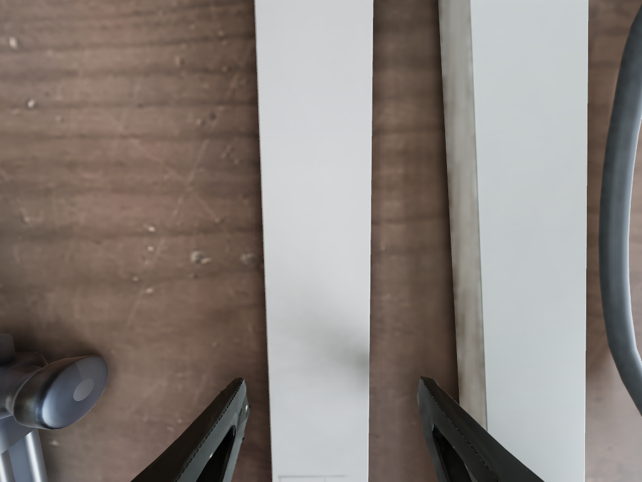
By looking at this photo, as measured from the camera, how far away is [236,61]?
0.094m

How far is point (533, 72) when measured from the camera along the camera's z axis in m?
0.076

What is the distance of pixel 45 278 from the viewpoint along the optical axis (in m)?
0.103

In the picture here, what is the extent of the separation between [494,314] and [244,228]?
4.38 inches

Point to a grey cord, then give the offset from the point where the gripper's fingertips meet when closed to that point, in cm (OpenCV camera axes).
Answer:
[620, 172], offset (12.2, -8.9, 0.3)

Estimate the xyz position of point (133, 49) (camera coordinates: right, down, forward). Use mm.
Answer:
(-81, -83, 93)

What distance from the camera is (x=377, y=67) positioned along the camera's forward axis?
9.4 cm

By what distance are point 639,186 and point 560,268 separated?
2.61 inches

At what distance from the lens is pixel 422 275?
10.3 cm

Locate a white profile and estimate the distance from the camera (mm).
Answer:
(316, 152), 79 mm

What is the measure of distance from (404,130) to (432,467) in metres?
0.169

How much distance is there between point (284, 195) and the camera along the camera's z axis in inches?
3.16

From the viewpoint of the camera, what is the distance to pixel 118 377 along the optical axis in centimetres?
10.8

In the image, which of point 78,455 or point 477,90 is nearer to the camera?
point 477,90

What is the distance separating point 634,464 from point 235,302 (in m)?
0.222

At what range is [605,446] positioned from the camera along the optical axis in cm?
11.1

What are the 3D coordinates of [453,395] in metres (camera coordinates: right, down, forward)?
(0.067, 0.078, 0.108)

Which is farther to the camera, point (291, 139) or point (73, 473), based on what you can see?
point (73, 473)
